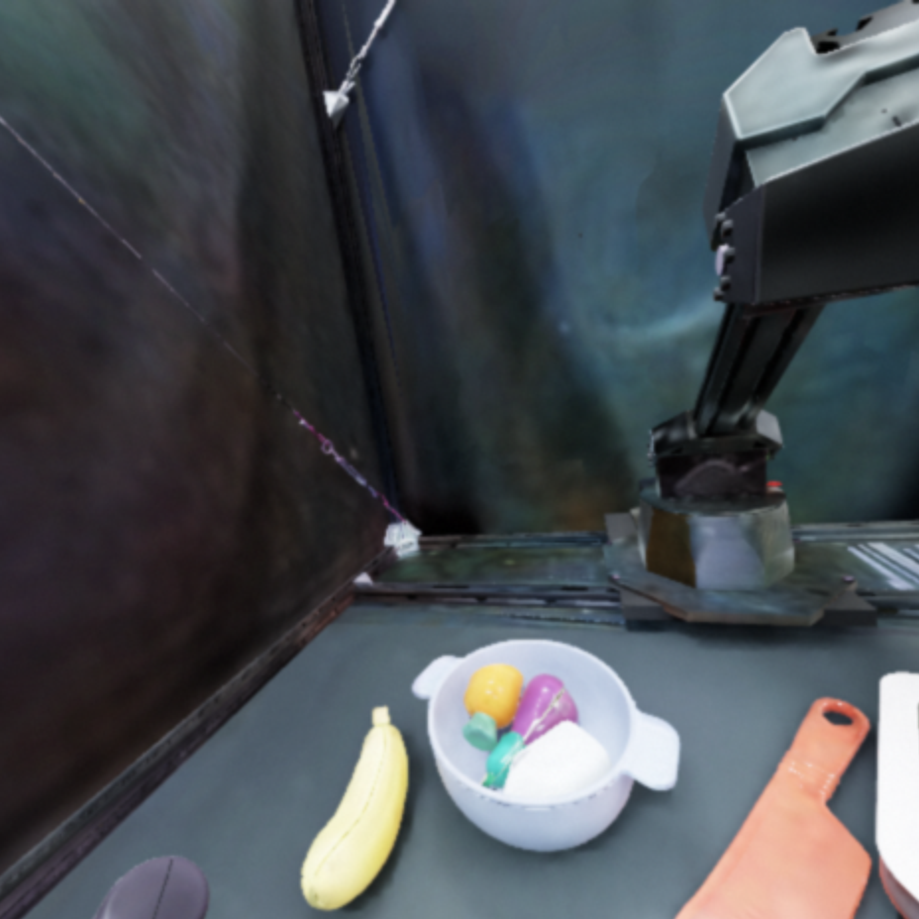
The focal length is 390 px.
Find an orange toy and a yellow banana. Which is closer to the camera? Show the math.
Orange toy: pixel (494, 684), depth ≈ 25.6 cm
Yellow banana: pixel (369, 799), depth ≈ 21.3 cm
Compare the depths: 21.3 < 25.6
Closer to the camera: yellow banana
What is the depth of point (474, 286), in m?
0.56
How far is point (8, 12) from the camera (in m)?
0.26
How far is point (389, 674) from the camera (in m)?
0.36
